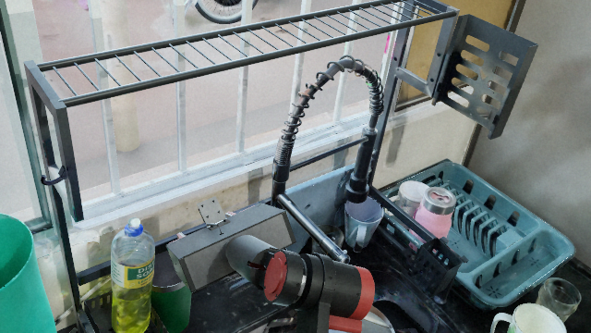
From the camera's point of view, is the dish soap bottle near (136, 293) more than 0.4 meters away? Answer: yes
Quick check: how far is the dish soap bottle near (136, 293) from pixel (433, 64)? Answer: 0.631 meters
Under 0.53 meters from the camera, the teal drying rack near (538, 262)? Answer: no
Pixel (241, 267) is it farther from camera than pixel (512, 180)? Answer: no
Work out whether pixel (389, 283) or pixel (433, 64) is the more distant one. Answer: pixel (389, 283)
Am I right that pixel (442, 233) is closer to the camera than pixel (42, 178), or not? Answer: no
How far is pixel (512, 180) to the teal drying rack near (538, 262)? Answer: 0.259 meters
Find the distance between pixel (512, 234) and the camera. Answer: 1.204 meters
